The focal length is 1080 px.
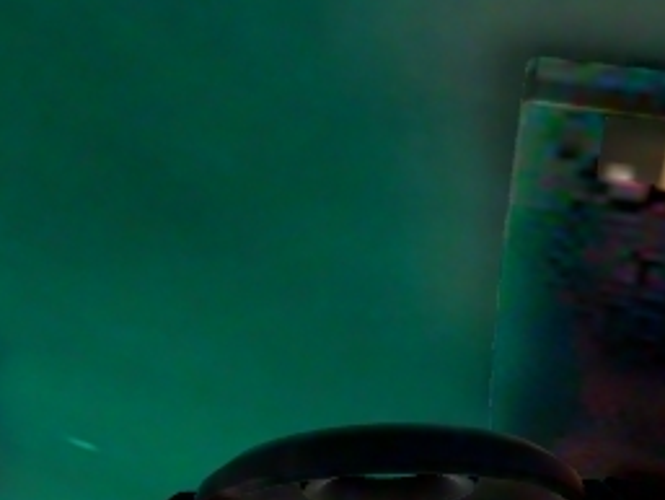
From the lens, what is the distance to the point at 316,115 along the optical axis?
0.160m

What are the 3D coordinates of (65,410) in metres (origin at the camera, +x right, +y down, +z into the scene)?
(-0.066, 0.040, 0.270)

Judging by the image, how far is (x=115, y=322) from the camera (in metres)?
0.227

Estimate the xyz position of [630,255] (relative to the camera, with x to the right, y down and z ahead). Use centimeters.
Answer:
(4.3, 0.1, 15.4)

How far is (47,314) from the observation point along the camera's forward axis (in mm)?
231

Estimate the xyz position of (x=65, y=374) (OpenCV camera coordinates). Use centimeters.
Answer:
(-6.2, 2.9, 25.3)

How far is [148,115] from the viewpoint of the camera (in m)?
0.170

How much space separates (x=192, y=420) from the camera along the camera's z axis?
25.6 centimetres

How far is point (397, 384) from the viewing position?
0.716 feet

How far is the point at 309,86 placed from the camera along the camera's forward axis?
156mm

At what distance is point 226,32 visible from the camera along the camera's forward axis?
0.152m

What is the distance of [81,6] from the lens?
0.510 feet

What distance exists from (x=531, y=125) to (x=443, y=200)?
3.2cm
